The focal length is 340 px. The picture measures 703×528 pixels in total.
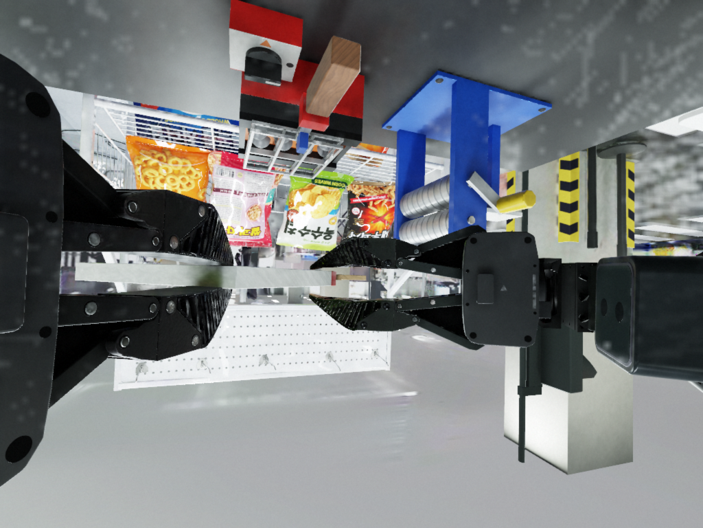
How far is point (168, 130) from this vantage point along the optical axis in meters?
0.728

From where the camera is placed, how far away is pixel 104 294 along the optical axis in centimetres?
12.6

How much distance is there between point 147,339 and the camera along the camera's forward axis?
0.118m

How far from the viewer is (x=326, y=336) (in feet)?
3.042

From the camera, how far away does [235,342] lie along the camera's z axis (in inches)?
33.17

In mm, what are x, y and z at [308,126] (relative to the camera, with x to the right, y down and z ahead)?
(-44, -140, 341)

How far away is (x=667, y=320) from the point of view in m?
0.123

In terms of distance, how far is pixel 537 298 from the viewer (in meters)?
0.225

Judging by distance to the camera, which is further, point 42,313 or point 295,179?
point 295,179

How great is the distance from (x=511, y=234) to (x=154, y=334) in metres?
0.217

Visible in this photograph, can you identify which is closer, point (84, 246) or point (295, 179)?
point (84, 246)

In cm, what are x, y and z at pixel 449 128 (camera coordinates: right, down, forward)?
(16.4, -22.6, 56.2)

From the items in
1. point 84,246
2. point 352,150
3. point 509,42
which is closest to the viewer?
point 84,246

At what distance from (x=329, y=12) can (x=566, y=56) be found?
0.905ft

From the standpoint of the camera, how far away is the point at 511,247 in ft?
0.756

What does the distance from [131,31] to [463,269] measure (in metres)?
0.443

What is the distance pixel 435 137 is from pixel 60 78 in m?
0.576

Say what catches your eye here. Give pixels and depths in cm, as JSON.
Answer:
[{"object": "roller", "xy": [465, 191], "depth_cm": 42.7}, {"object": "green chip snack bag", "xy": [318, 196], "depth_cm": 83.1}, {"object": "grill", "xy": [334, 69], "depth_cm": 25.5}, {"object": "white box", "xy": [250, 280], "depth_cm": 18.2}]
